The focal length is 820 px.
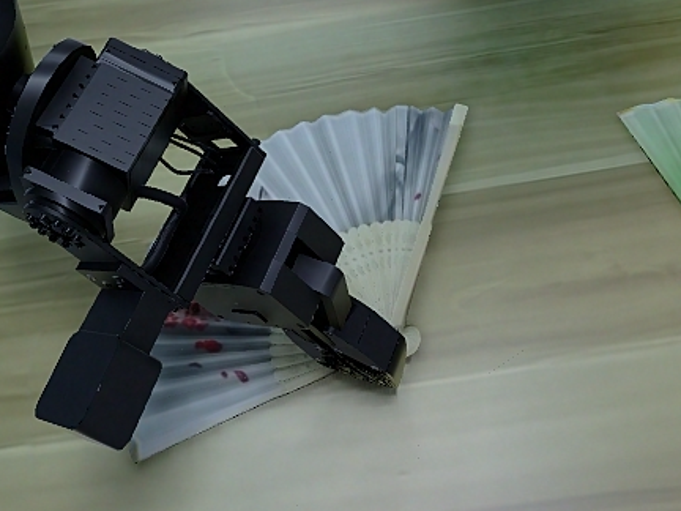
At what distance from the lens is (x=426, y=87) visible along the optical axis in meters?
0.662

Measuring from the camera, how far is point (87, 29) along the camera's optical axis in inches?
27.41

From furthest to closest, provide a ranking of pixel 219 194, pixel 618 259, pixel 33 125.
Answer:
pixel 618 259, pixel 219 194, pixel 33 125

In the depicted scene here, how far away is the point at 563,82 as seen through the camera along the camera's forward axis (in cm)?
66.1

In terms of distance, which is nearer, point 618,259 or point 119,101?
point 119,101

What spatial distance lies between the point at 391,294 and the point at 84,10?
1.254 feet

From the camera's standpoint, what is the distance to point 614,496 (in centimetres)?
52.9

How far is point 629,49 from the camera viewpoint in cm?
67.3

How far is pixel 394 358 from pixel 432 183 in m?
0.156

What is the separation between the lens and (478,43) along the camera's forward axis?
0.679 meters

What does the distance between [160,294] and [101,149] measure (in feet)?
0.244

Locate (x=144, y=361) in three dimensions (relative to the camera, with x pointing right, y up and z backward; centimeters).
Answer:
(-9.2, -5.0, -37.9)

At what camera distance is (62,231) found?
14.32 inches

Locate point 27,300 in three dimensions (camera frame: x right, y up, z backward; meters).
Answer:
(-0.230, -0.033, -0.591)

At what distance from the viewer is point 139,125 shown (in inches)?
14.51

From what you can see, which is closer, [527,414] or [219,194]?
[219,194]

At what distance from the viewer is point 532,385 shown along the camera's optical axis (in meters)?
0.559

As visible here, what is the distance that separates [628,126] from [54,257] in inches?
17.57

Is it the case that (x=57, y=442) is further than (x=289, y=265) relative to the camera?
Yes

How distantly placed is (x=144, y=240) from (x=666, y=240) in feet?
1.241

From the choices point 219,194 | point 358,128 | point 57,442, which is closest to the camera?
point 219,194

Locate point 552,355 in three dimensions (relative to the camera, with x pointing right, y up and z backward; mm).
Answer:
(142, -67, -568)

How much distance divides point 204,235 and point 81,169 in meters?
0.073
